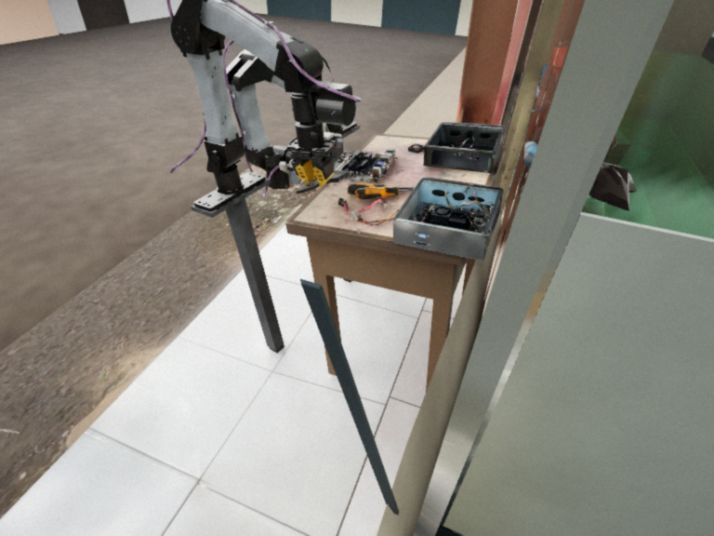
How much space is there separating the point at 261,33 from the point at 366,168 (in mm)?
472

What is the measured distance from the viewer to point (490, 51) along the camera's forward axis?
5.254 feet

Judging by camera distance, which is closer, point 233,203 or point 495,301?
point 495,301

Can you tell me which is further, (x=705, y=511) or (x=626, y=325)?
(x=705, y=511)

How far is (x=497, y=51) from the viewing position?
1.593 m

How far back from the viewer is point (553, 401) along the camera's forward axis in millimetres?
511

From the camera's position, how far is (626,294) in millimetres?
396

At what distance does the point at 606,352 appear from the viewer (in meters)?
0.442

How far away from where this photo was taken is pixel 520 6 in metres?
1.435

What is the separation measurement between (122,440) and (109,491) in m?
0.145

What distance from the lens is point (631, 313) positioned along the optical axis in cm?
40.5

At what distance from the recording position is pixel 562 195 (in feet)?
0.822

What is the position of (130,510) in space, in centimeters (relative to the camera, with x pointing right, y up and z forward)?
(-58.7, -62.8, 106.4)

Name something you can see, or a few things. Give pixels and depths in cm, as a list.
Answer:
- empty black pc case [477,142]: 125.8 cm
- black mini pc case [446,210]: 89.6 cm
- long yellow handled screwdriver [376,193]: 102.9 cm

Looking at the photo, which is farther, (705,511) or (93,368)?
(93,368)

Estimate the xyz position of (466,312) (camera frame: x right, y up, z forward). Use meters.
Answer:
(0.315, -0.127, 1.183)

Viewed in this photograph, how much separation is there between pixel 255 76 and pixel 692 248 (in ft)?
3.354

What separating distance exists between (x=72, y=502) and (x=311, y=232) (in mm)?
955
